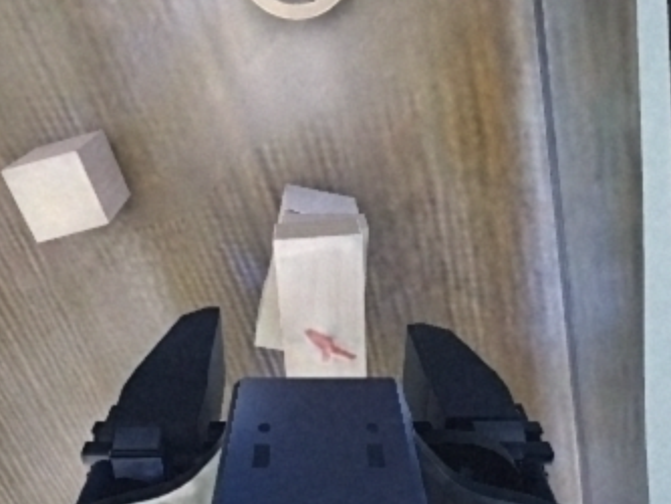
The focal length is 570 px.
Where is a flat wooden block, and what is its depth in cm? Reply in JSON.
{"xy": [313, 250], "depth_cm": 18.3}
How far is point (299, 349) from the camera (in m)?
0.198
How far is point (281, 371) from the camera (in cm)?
27.5
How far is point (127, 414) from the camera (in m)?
0.118
